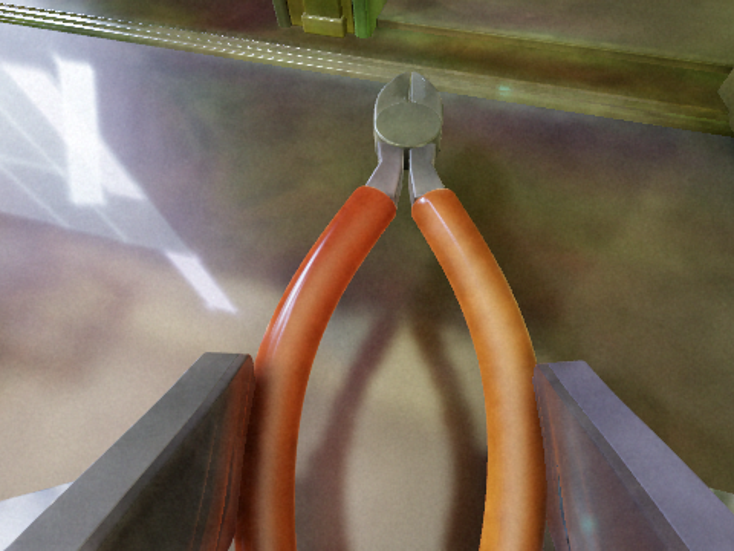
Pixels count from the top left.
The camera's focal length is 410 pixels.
Input: gripper to the spot at [649, 227]: go left or go right? Tell me briefly.
Output: Right, judging by the image.
Input: gripper to the spot at [494, 94]: go left or go right? Tell me briefly.
Output: Right, judging by the image.
Input: gripper to the spot at [135, 163]: go left or go right? Tell me briefly.
Output: Left, judging by the image.
Input: Please estimate how far the spot at [135, 163] lies ahead of the gripper tips along its pointing axis. Measure in cm. Tell me briefly.
Output: Roughly 9.2 cm.
Input: What's the gripper-frame vertical offset between the gripper's line and the spot at [649, 227] in cm? Tell me briefly.
Output: Should be 2.0 cm up.
Input: Would a 22 cm advance of the TCP along its approach vector fall short of the spot at [494, 94]?
Output: no
